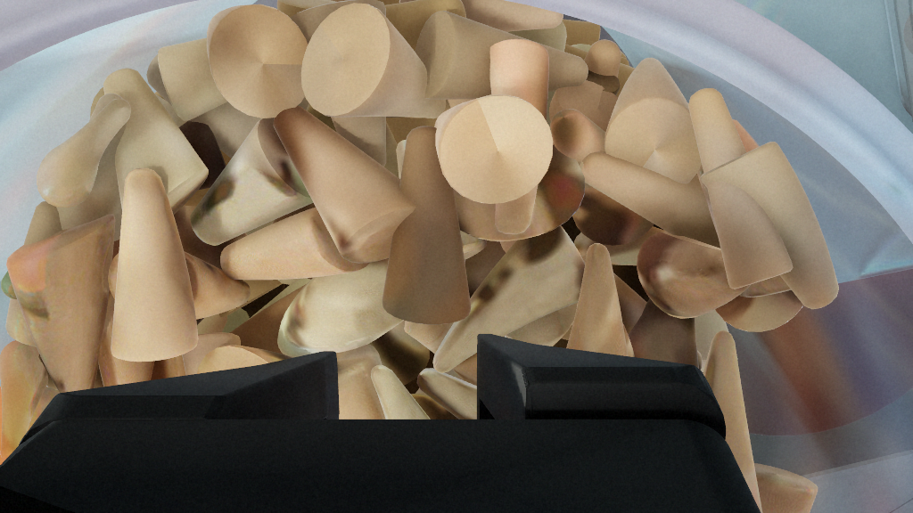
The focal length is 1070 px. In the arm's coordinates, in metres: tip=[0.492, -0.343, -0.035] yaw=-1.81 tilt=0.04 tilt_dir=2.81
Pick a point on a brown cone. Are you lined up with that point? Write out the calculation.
Brown cone: at (429, 279)
Going straight down, the gripper lands at: (412, 322)
Gap right in the image ≈ 0.004 m
Gap up in the image ≈ 0.008 m
Image right, in the arm's axes = (cos(yaw), sin(yaw)) = (cos(-1.81), sin(-1.81)) = (-0.237, -0.972)
Image up, in the arm's axes = (-sin(yaw), cos(yaw)) = (0.972, -0.237)
Move = gap right * image right + gap up * image up = 0.004 * (-0.237, -0.972) + 0.008 * (0.972, -0.237) = (0.007, -0.006) m
New position = tip + move = (0.492, -0.343) + (0.007, -0.006) = (0.499, -0.349) m
Distance to move = sqrt(0.007^2 + (-0.006)^2) = 0.009 m
Lined up (within 0.02 m)? 0.009 < 0.02, so yes
